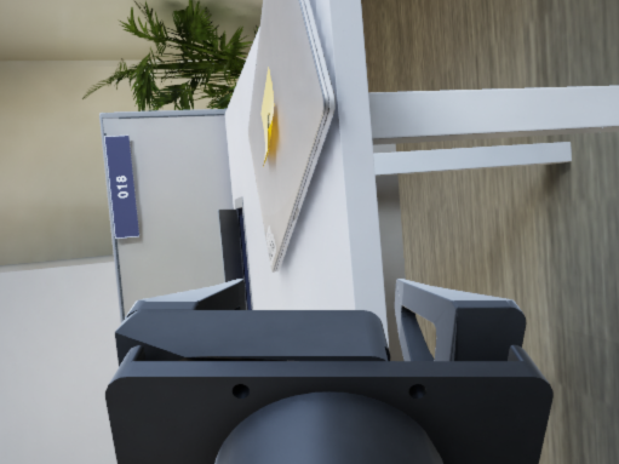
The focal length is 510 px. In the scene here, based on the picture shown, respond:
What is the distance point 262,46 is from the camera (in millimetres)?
545

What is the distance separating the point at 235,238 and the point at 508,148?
70.1 centimetres

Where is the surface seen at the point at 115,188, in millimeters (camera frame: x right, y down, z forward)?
(-420, -95, 1102)

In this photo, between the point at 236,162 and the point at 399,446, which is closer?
the point at 399,446

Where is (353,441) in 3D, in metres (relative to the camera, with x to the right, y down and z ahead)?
(0.009, 0.042, 0.101)

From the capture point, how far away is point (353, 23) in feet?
1.220

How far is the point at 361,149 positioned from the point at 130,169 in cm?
85.4

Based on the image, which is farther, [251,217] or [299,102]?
[251,217]

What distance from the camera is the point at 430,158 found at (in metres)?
1.195

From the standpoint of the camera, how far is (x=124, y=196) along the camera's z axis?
1.106 metres

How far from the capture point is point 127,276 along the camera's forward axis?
1123 millimetres

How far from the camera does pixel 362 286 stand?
14.81 inches

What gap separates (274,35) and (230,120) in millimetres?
574

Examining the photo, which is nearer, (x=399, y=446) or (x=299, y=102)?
(x=399, y=446)

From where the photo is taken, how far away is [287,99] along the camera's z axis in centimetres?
45.2

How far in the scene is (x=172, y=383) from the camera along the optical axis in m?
0.114

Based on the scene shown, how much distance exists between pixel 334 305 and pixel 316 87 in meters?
0.177
